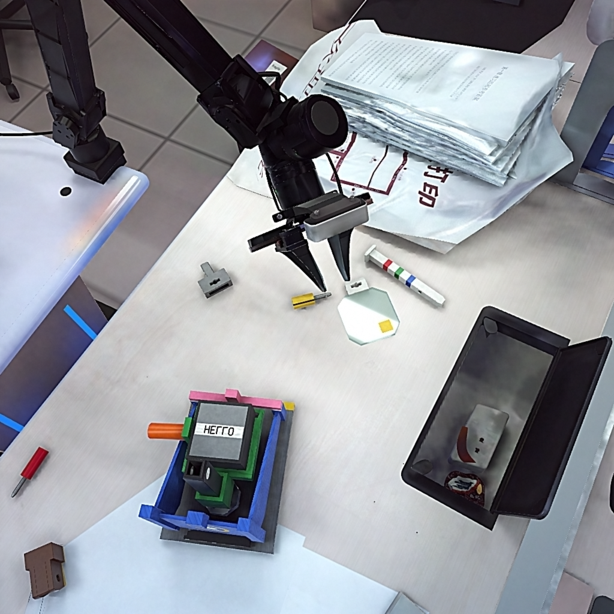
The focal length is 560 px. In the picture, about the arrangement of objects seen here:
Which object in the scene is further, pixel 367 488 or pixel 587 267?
pixel 587 267

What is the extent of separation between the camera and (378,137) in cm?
87.3

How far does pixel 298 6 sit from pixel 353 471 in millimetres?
2156

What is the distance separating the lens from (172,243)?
856mm

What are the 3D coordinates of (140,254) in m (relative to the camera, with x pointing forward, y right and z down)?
(1.773, -0.525, -0.165)

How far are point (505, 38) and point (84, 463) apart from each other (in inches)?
38.22

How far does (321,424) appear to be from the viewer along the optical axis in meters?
0.704

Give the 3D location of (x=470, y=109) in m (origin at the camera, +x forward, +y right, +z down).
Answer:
(0.812, 0.236, -0.284)

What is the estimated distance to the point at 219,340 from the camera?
77.1 cm

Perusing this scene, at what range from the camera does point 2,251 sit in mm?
880

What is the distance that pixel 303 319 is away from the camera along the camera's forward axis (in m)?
0.776

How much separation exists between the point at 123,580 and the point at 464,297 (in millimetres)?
549

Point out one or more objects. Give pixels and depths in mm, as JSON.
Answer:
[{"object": "square black box", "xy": [222, 434], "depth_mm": 618}, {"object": "cradle", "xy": [228, 474], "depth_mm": 611}, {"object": "black rectangular panel", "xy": [578, 384], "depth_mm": 649}, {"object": "pole", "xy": [402, 273], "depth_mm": 780}]

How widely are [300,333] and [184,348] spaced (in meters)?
0.159

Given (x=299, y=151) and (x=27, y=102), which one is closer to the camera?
(x=299, y=151)

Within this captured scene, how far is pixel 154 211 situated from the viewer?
6.070ft

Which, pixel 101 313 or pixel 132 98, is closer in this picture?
pixel 101 313

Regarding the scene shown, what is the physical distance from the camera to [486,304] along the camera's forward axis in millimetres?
763
